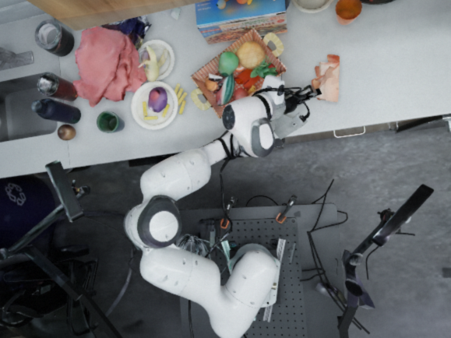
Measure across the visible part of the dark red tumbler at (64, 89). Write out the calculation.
Real size ≈ 7.8 cm
Edge pixels: (61, 100), (67, 80)
Size in pixels = √((67 - 61)² + (100 - 80)²) = 21 px
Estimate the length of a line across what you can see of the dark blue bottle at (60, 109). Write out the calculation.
Real size ≈ 6.8 cm
Edge pixels: (57, 121), (62, 102)
Size in pixels = √((62 - 57)² + (121 - 102)²) = 20 px
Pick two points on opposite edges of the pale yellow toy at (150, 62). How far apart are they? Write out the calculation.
Real size ≈ 10.3 cm
Edge pixels: (147, 79), (154, 50)
Size in pixels = √((154 - 147)² + (79 - 50)²) = 30 px
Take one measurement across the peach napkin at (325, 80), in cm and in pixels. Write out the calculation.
Real size ≈ 13.2 cm
Edge pixels: (324, 100), (326, 62)
Size in pixels = √((326 - 324)² + (100 - 62)²) = 38 px
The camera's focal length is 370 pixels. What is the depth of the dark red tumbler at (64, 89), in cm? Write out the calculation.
Distance = focal length × real size / size in pixels = 370 × 7.8 / 21 = 137.4 cm
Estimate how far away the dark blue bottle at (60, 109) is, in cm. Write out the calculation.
Distance = focal length × real size / size in pixels = 370 × 6.8 / 20 = 125.8 cm
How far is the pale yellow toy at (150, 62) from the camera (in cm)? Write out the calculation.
Distance = focal length × real size / size in pixels = 370 × 10.3 / 30 = 127.0 cm
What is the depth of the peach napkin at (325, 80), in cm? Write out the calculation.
Distance = focal length × real size / size in pixels = 370 × 13.2 / 38 = 128.5 cm
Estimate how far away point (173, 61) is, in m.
1.353
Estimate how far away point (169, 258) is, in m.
0.898
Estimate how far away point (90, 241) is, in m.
2.378
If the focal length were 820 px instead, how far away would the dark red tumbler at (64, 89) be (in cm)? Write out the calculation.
Distance = focal length × real size / size in pixels = 820 × 7.8 / 21 = 304.6 cm
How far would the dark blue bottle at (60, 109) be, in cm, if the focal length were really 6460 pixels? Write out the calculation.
Distance = focal length × real size / size in pixels = 6460 × 6.8 / 20 = 2196.4 cm
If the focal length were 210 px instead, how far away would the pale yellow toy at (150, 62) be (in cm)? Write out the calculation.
Distance = focal length × real size / size in pixels = 210 × 10.3 / 30 = 72.1 cm
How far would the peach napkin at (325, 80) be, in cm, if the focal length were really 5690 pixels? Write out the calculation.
Distance = focal length × real size / size in pixels = 5690 × 13.2 / 38 = 1976.5 cm
